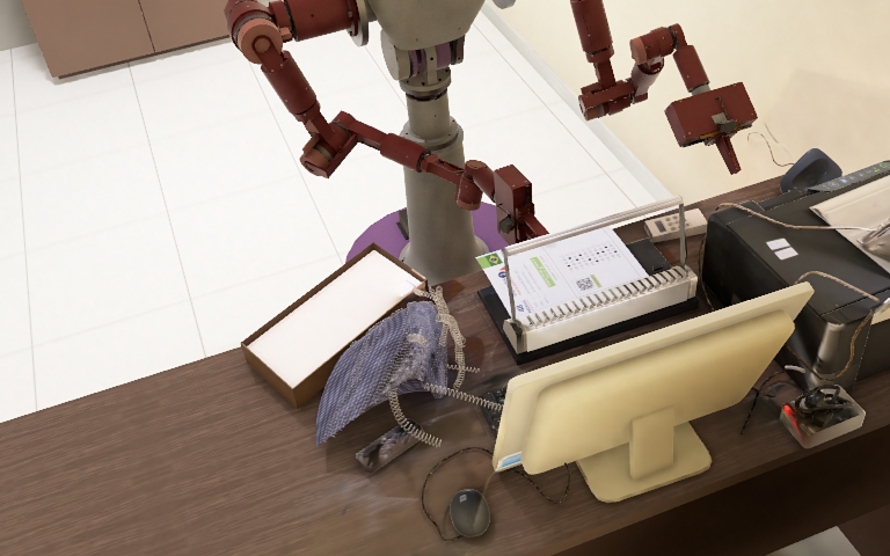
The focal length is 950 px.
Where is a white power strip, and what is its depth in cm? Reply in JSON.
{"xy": [801, 426], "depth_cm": 149.0}
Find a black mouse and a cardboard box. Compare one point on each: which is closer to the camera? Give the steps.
Black mouse: pixel (467, 520), depth ~ 142.5 cm
Cardboard box: pixel (286, 390), depth ~ 163.7 cm
Compare the depths: 142.5 < 163.7
Closer to the camera: black mouse
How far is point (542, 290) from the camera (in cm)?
178.2
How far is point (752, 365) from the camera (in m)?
1.389
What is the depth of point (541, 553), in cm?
141.7
